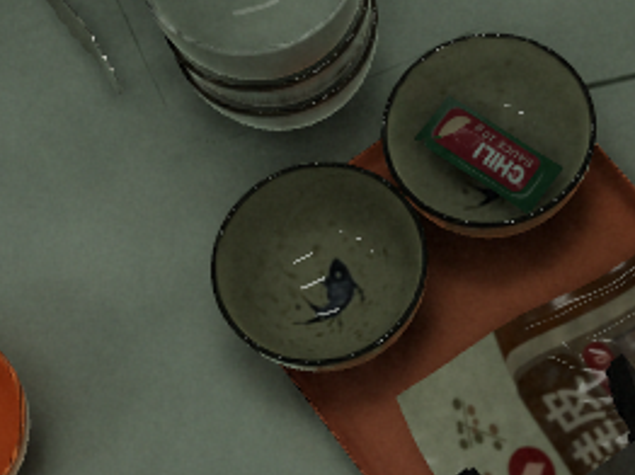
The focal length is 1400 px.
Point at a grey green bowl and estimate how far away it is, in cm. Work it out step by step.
Pixel: (357, 265)
Opposite edges: (210, 266), (428, 266)
Apparent span = 428 - 210 = 218 px
Physical span ≈ 11.5 cm
Distance = focal length × physical span / apparent span = 1400 × 11.5 / 218 = 73.9 cm
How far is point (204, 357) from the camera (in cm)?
78.2
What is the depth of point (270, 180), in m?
0.744
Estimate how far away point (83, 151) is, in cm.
82.6
